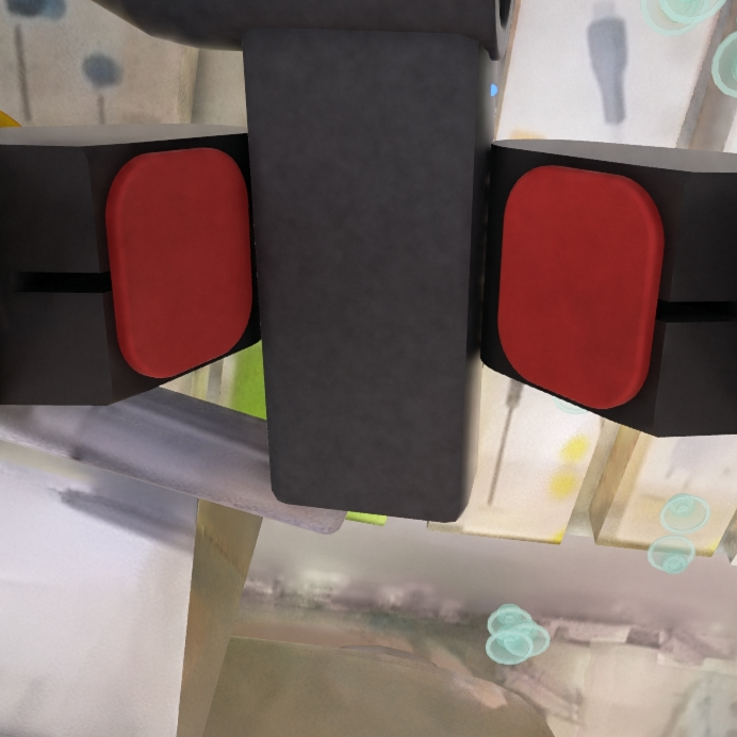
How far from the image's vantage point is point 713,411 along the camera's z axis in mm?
119

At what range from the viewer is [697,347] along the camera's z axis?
115 millimetres

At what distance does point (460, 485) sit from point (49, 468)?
13.6 centimetres

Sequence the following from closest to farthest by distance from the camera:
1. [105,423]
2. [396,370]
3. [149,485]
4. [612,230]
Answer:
[612,230]
[396,370]
[105,423]
[149,485]

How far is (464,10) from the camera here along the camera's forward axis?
120 mm

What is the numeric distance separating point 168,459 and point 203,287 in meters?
0.080

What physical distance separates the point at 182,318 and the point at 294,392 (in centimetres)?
2.8

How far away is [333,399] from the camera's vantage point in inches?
6.06

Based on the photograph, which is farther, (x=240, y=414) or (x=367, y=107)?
(x=240, y=414)

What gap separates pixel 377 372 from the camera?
15.0cm

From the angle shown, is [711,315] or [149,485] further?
[149,485]

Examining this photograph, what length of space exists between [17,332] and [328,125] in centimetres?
5.6

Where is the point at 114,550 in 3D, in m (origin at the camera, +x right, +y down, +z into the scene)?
(-0.075, 0.054, 0.256)

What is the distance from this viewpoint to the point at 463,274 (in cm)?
13.9

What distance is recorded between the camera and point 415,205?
136 mm

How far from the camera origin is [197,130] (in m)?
0.148

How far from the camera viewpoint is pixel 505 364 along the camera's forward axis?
143mm

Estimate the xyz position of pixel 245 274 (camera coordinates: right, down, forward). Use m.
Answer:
(-0.021, -0.016, 0.148)

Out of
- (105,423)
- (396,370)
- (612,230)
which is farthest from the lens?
(105,423)

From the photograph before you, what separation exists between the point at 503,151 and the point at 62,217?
6.7 cm

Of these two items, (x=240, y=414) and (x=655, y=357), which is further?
(x=240, y=414)

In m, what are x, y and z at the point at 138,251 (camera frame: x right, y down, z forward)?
(-0.033, -0.017, 0.126)

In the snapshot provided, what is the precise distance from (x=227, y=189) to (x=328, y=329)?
29mm
